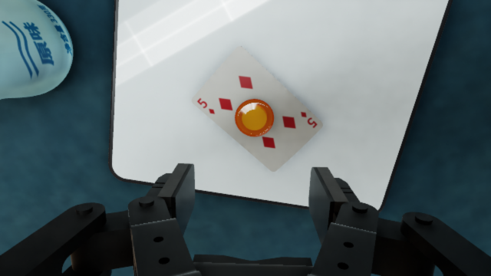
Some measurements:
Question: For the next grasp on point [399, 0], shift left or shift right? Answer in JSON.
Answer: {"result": "right"}

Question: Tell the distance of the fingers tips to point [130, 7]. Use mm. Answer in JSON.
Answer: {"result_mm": 162}

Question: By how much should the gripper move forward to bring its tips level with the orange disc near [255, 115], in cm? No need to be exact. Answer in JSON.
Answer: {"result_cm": 10}

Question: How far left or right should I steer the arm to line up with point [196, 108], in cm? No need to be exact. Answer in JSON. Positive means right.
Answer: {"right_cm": -4}

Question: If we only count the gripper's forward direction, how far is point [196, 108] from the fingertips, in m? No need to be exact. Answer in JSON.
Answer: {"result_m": 0.11}

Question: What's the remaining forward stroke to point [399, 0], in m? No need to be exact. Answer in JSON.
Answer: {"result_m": 0.11}

